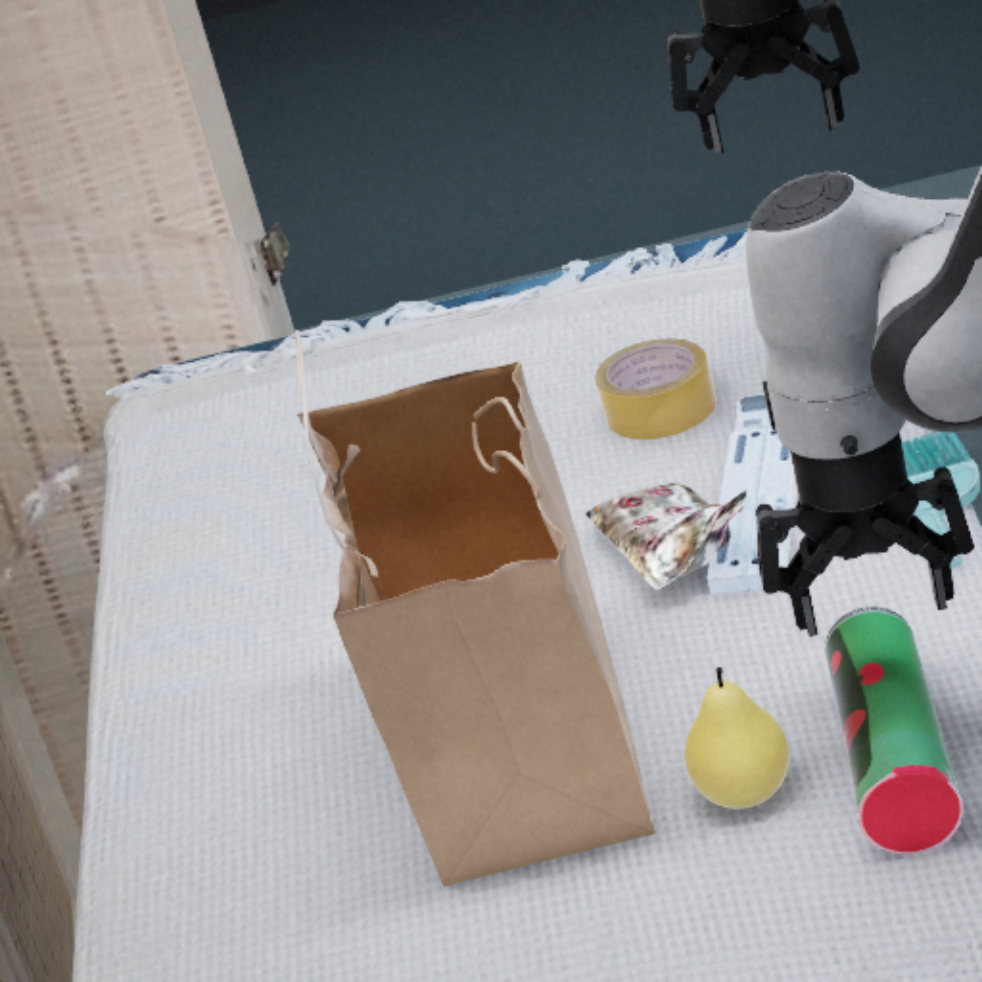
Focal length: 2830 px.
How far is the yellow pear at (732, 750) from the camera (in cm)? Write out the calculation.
Actual size ≈ 7.7 cm
Edge pixels: (697, 717), (775, 791)
Size in the image = √((775 - 697)² + (791 - 717)²) = 108 px
Distance = focal length × actual size / size in the image = 2830 × 7.7 / 108 = 201.8 cm
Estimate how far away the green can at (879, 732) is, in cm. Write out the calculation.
Actual size ≈ 6.7 cm
Edge pixels: (844, 743), (935, 717)
Size in the image = √((935 - 844)² + (743 - 717)²) = 95 px
Distance = focal length × actual size / size in the image = 2830 × 6.7 / 95 = 199.6 cm
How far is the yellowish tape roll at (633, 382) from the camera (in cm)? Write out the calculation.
Actual size ≈ 10.0 cm
Edge pixels: (601, 402), (711, 375)
Size in the image = √((711 - 601)² + (402 - 375)²) = 113 px
Distance = focal length × actual size / size in the image = 2830 × 10.0 / 113 = 250.4 cm
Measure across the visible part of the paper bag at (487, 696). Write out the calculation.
Actual size ≈ 37.9 cm
Edge pixels: (405, 387), (533, 864)
Size in the image = √((533 - 405)² + (864 - 387)²) = 494 px
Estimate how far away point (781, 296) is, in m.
1.82
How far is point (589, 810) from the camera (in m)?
2.01
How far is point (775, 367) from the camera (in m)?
1.87
